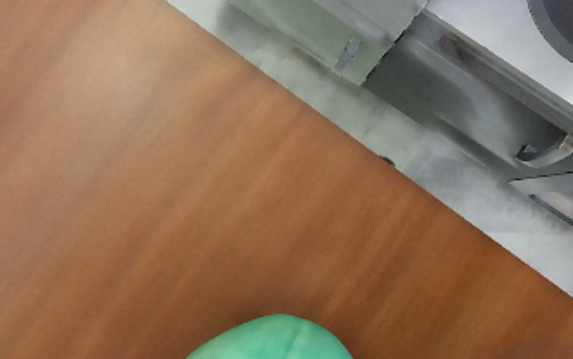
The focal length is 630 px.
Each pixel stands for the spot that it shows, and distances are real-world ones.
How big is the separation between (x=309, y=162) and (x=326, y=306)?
0.177ft

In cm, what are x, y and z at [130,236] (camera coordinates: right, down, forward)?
(-5.8, 2.1, 23.2)

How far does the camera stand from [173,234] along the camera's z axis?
9.17 inches

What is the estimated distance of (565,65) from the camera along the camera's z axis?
54.6 centimetres

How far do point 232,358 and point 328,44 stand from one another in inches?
26.38

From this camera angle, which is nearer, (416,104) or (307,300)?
(307,300)

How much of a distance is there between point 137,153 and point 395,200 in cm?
9.8

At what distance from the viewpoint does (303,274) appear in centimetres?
23.4

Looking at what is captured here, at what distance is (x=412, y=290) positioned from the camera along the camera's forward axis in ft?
0.775

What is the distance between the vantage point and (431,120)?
2.803 ft

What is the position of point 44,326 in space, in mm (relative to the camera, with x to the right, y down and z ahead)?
(-90, 55, 229)

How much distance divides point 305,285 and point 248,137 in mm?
59

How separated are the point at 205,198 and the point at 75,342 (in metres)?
0.072

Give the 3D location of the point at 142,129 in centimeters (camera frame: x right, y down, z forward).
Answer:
(-5.4, -1.9, 23.5)

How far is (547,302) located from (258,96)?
0.435 feet

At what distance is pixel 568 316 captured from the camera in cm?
23.8

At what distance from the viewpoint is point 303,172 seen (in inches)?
9.32

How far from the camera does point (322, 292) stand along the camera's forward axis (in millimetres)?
234

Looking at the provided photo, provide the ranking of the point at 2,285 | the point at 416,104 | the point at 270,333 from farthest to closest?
the point at 416,104
the point at 2,285
the point at 270,333

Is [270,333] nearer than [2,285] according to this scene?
Yes

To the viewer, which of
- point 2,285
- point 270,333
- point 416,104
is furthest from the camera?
point 416,104

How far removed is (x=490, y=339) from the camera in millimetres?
237
